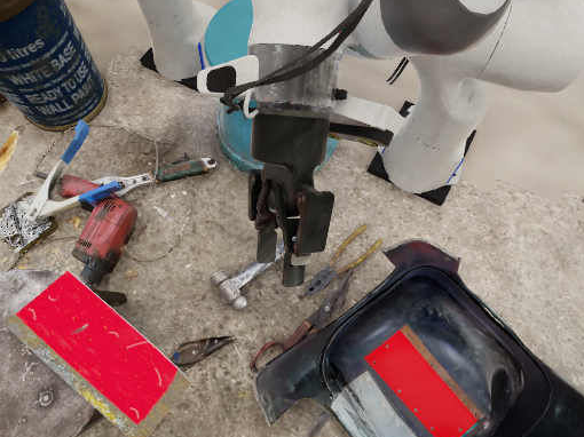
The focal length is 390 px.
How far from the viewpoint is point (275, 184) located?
384 mm

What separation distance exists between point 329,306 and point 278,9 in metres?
0.536

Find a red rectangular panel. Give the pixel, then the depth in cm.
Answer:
[132,381], 45.0 cm

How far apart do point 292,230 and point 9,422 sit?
1.246 feet

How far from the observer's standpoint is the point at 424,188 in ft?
2.673

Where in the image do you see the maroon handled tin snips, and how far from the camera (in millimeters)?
(336, 301), 744 millimeters

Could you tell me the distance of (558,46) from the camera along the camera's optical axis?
493 millimetres

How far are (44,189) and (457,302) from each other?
83.4cm

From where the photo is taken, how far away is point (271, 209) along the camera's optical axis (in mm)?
411

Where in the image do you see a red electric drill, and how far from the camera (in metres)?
[111, 224], 0.735 metres

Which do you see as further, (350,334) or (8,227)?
(8,227)

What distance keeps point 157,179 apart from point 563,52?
0.712 metres

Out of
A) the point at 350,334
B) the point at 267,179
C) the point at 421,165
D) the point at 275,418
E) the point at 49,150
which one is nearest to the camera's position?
the point at 267,179

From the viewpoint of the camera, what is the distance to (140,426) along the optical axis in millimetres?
437

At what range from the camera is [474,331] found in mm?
652

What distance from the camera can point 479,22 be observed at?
0.289 meters

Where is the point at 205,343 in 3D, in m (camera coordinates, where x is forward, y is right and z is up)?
(0.708, -0.157, -0.228)

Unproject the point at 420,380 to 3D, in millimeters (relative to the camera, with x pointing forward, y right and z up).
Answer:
(606, 198, -250)

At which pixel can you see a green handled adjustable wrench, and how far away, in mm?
(180,172), 832 mm

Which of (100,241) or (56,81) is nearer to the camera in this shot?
(100,241)

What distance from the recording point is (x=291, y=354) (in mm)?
598
